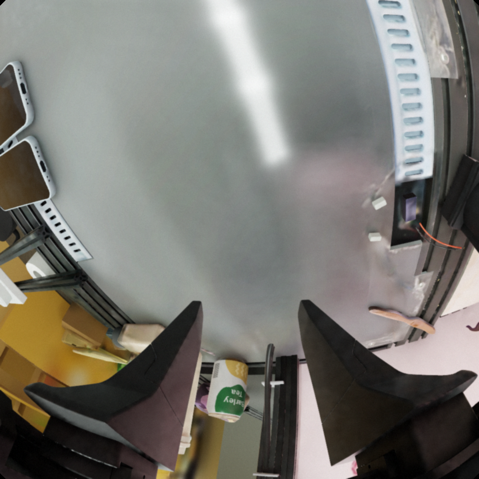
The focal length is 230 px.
required lateral move for the surface at (58, 70): Left.
the surface at (227, 213) lateral side relative to the gripper: Left.
the surface at (276, 334) depth estimate: 315 mm.
pre-approach TCP alignment for the mobile phone located at (22, 175): Left by 248 mm; up by 67 mm.
fingertips → the brown wooden utensil: 275 mm.
axial distance tip to the mobile phone located at (22, 175): 104 mm.
the drink can horizontal side vs hand: Left.
viewer distance to the drink can: 340 mm.
